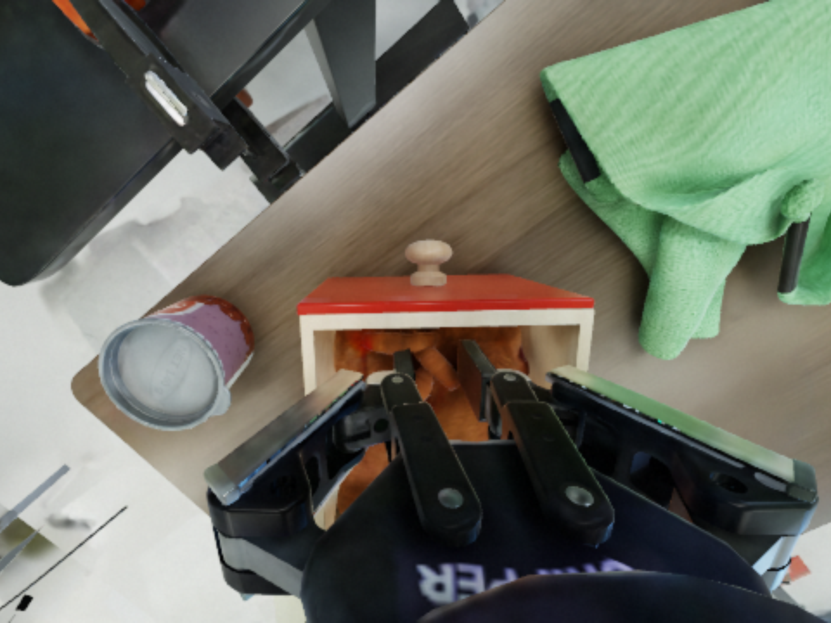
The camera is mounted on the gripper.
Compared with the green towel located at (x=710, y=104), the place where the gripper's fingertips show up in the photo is lower.
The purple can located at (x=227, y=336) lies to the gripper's left.
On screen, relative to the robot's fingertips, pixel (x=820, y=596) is lower.
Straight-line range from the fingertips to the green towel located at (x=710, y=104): 16.4 cm.
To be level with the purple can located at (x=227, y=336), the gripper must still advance 2.7 cm.
